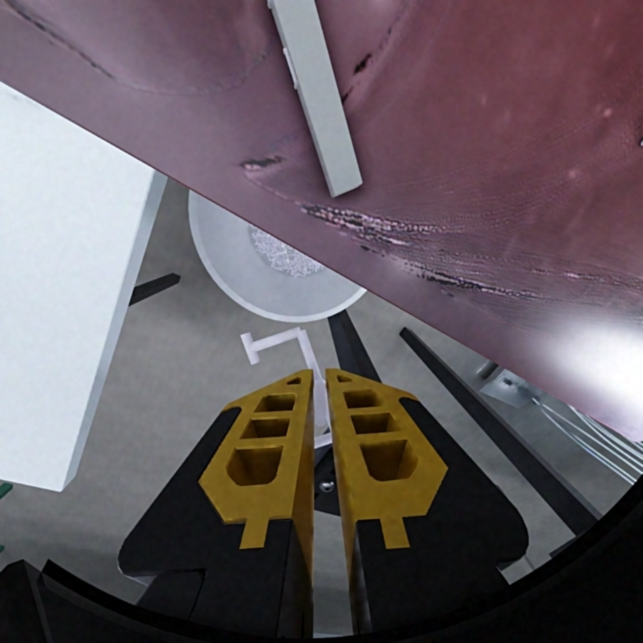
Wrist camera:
Query: nearer the camera? point 278,620 or point 323,162
Result: Point 278,620 sits closer.
Query: Less than 4 centimeters from the camera: is that where the grey bar located at 314,91 is? Answer yes or no.
Result: No
Query: please estimate depth for point 277,0
Roughly is fine.
Result: Close to 9 centimeters.
